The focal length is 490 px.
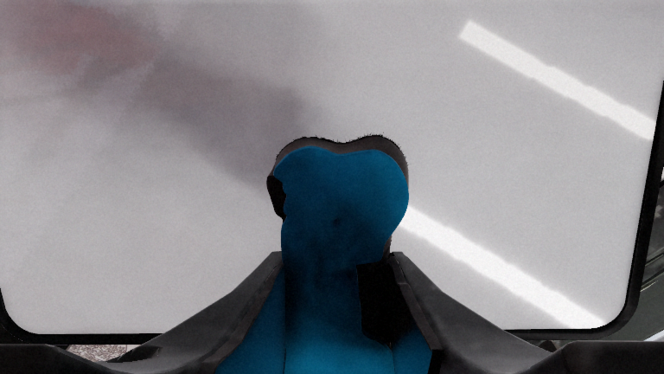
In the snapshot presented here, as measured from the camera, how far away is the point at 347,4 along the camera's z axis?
18.8 centimetres

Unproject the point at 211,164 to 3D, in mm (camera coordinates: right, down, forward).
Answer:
(-52, -9, 209)

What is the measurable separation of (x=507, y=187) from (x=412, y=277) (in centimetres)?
10.5

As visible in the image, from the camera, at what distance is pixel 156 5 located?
0.190m

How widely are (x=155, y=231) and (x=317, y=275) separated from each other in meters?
0.115

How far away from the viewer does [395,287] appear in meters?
0.124

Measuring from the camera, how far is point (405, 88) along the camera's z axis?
0.647ft

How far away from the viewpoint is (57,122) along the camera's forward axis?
205 millimetres

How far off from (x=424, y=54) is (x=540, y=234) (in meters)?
0.094

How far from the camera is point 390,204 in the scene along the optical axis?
0.125 meters

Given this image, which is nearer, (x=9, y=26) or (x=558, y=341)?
(x=9, y=26)

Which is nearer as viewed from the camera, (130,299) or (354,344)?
(354,344)

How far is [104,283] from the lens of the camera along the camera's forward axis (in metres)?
0.228

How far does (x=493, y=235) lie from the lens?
0.708 feet

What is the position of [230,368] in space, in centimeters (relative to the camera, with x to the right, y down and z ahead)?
(-1.6, 2.9, 7.9)

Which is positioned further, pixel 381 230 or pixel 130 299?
pixel 130 299
